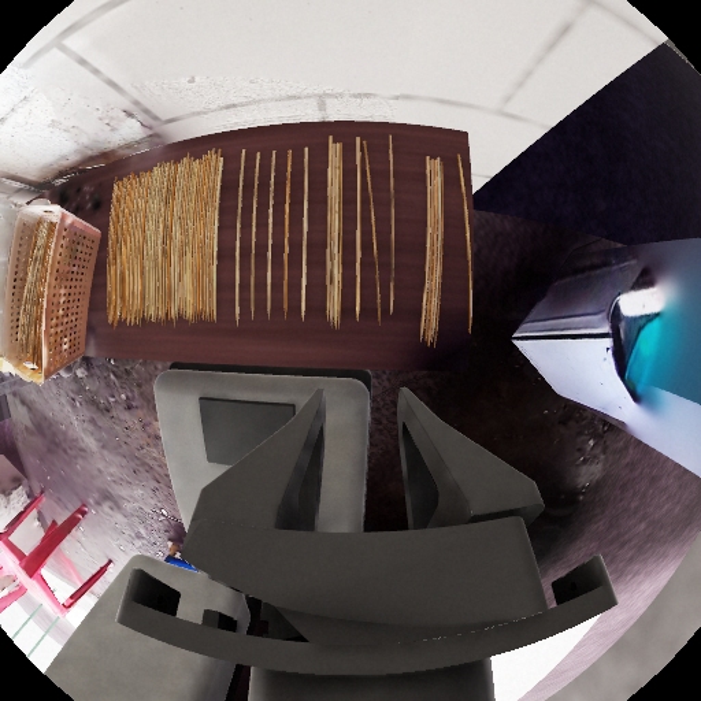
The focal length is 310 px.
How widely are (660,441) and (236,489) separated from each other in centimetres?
57.4

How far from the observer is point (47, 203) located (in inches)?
9.40

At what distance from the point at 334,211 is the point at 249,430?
42.5cm

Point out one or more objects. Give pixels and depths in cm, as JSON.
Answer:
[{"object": "red plastic chair", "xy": [55, 533], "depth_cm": 65.7}, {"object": "pinkish perforated basket", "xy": [63, 221], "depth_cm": 25.3}]

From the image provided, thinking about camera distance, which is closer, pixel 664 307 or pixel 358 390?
pixel 664 307

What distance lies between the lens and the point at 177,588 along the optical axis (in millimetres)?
240

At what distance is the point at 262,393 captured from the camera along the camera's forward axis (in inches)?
21.86

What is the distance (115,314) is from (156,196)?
183mm

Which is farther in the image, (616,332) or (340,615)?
(616,332)

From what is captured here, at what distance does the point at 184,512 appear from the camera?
0.613 metres

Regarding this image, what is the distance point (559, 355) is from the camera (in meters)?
0.457

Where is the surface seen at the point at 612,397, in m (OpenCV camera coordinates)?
(0.429, 0.077, 0.370)

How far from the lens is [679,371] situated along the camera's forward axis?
0.206m

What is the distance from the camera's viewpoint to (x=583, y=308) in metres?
0.454

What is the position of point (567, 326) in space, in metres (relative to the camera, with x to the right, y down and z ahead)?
(0.405, -0.045, 0.474)

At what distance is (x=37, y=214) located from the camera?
27.4 centimetres

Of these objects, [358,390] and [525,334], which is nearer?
[358,390]

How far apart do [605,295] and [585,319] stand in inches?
2.53
